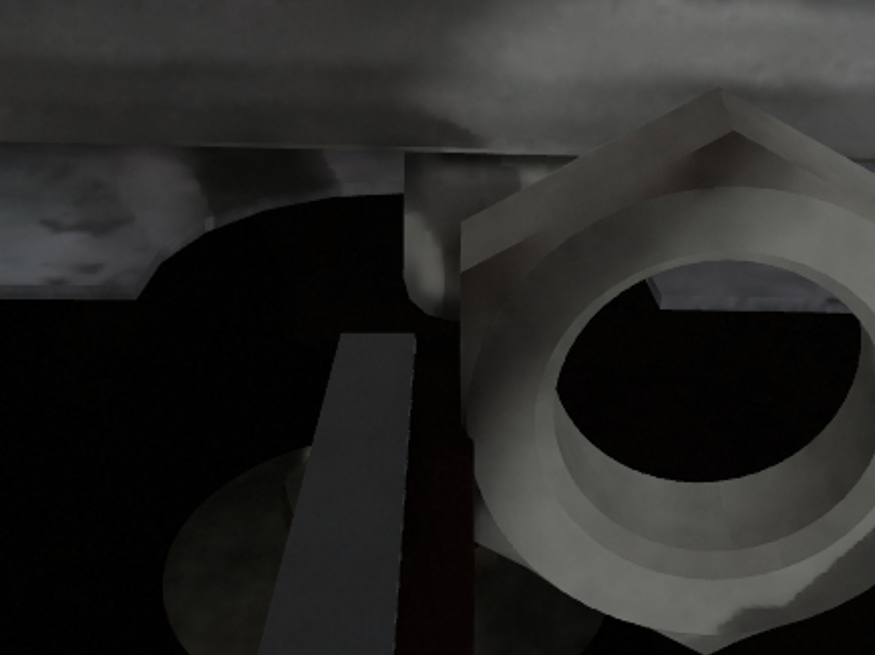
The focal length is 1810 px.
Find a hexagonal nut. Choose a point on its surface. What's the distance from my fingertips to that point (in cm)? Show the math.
Where the fingertips would meet: at (695, 481), depth ≈ 9.3 cm
Hexagonal nut: at (761, 565), depth ≈ 8.6 cm
Ahead = object depth - fingertip depth = 8.6 - 9.3 = -0.7 cm
Right of the fingertips ≈ 0.2 cm
Down from the fingertips ≈ 0.2 cm
Total distance = √(ahead² + right² + down²) = √((-0.7)² + 0.2² + 0.2²) = 0.8 cm
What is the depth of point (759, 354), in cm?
26.3
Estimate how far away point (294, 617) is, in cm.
7.0
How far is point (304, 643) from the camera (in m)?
0.068
